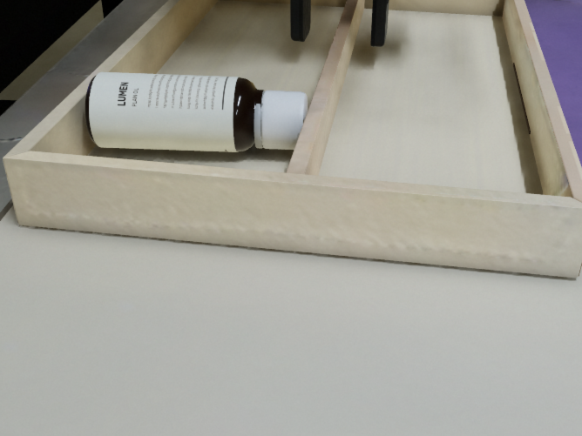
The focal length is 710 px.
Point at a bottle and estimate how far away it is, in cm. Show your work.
Location: (229, 116)
Endpoints: (84, 109), (254, 115)
Span in pixels = sqrt((254 - 84)**2 + (115 - 109)**2) = 170 px
Real span ~ 5.9 cm
Depth = focal length * real span / span in pixels = 710 * 5.9 / 170 = 24.6 cm
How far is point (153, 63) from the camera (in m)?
0.330
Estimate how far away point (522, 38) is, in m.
0.336
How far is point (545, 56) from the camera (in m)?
0.379
